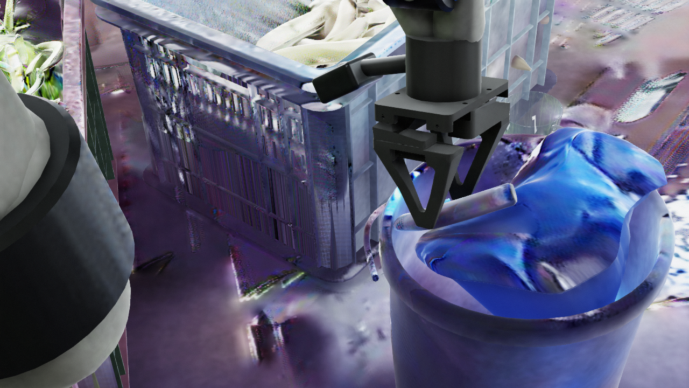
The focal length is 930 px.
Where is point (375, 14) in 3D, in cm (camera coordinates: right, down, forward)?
(4.4, -25.2, 130.9)

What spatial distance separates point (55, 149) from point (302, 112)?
2.047ft

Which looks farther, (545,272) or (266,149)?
(266,149)

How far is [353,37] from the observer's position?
4.074ft

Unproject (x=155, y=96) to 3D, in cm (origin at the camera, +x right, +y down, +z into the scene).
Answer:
(-24.1, -12.4, 118.7)

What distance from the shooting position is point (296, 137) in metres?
0.996

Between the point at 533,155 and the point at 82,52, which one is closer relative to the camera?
the point at 533,155

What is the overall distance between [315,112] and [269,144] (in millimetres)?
110

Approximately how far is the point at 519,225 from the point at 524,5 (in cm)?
57.5

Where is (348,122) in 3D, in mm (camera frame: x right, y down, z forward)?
(4, -74, 964)

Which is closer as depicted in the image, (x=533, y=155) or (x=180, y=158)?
(x=533, y=155)

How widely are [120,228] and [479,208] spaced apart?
0.401 m

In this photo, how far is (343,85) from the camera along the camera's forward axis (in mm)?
734

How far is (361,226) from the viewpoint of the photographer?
1.085 meters

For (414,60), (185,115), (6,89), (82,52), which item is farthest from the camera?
(185,115)

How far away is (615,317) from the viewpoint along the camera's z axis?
0.695 meters

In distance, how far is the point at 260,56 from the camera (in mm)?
938

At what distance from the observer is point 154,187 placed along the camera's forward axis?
4.009 ft

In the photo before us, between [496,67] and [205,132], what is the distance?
1.296ft

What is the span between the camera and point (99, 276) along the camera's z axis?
0.342 meters

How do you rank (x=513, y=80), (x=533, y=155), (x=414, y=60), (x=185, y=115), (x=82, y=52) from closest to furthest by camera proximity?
(x=414, y=60) → (x=533, y=155) → (x=82, y=52) → (x=185, y=115) → (x=513, y=80)

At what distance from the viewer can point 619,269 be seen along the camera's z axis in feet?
2.437

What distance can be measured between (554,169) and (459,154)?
13.7 centimetres
